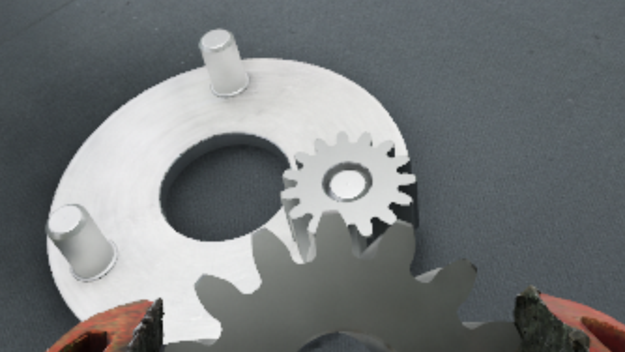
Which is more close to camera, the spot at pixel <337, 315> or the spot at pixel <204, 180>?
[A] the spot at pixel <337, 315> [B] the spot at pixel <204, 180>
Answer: [A]
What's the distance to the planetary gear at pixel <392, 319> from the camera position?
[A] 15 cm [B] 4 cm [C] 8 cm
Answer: [C]
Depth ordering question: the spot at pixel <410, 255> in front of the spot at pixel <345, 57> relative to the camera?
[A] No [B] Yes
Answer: [B]
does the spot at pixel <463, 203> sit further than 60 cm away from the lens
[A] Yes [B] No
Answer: [B]
